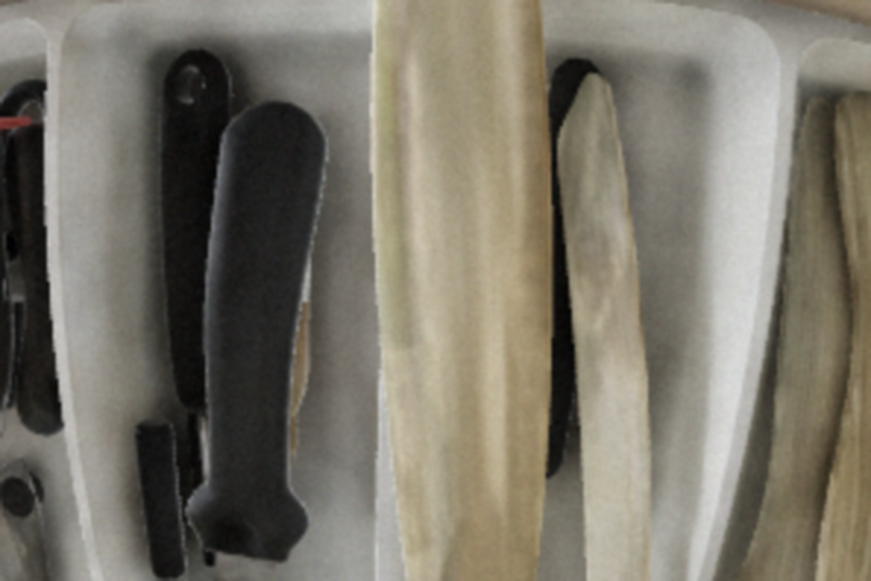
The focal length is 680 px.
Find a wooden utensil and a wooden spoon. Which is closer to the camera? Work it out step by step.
Wooden utensil: pixel (435, 71), depth ~ 7.7 cm
Wooden spoon: pixel (863, 441), depth ~ 17.7 cm
Depths: 7.7 < 17.7
Answer: wooden utensil
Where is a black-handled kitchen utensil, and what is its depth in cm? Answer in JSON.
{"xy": [265, 514], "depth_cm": 18.6}
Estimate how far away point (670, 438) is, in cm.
20.3
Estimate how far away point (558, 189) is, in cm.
17.5
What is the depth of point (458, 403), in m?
0.093
